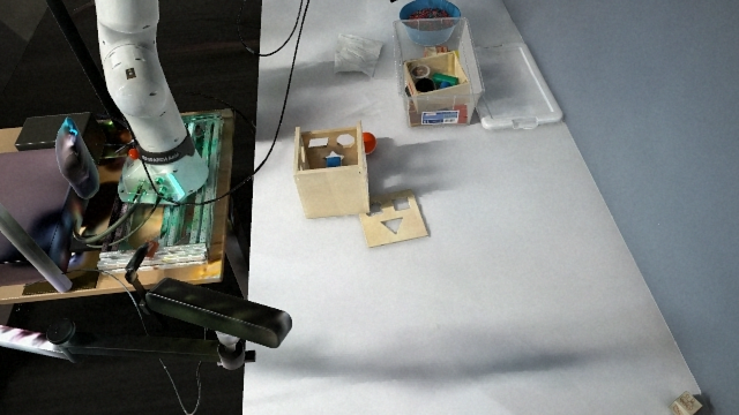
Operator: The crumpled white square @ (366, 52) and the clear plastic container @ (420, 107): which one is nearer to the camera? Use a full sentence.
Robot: Of the crumpled white square @ (366, 52) and the clear plastic container @ (420, 107), nearest the camera position is the clear plastic container.
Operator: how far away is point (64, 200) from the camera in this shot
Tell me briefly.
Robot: The depth of point (64, 200) is 127 cm.
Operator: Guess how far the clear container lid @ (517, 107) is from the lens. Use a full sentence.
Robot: The camera sees the clear container lid @ (517, 107) at a depth of 134 cm.
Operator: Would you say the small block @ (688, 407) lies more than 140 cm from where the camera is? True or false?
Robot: False
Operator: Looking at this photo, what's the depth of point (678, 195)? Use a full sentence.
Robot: From where the picture was taken, point (678, 195) is about 89 cm away.
